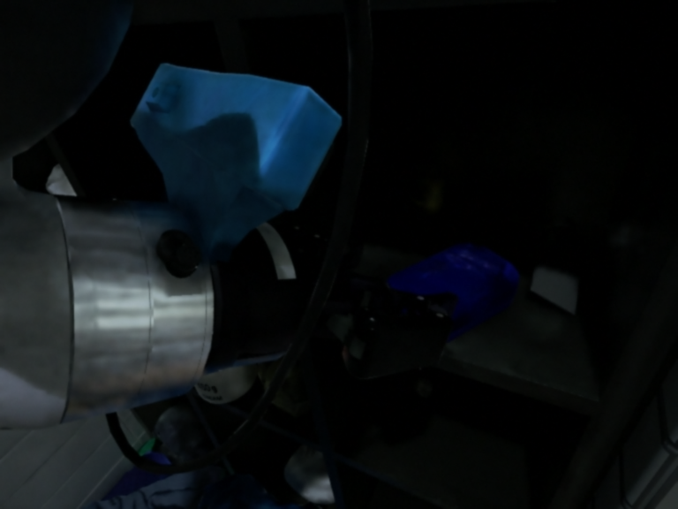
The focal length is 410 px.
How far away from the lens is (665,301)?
21.4 cm

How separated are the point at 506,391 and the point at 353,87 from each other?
1.853ft

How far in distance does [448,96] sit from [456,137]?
1.65 inches

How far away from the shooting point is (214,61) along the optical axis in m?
0.50

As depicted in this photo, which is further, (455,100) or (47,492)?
(47,492)

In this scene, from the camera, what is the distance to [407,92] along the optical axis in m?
0.41

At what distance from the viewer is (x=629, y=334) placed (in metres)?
0.24

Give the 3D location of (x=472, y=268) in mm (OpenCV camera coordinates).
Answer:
(113, 12, 345)

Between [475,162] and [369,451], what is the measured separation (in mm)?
371

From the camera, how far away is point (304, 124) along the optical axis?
0.13 meters

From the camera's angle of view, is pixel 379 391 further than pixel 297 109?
Yes

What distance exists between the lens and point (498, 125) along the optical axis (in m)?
0.39

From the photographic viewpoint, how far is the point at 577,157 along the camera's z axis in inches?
14.90

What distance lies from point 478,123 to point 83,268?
37.3 centimetres

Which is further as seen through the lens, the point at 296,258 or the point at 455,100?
the point at 455,100

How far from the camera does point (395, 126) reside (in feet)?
1.45

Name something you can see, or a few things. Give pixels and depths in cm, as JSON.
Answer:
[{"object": "blue soap box", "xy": [465, 328], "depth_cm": 32.5}, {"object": "yellow rounded cylinder", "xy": [419, 182], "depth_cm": 41.0}, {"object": "squeeze tube", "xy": [563, 258], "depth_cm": 35.9}]

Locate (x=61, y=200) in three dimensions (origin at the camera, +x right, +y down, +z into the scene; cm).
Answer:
(-9.9, -1.9, 14.6)
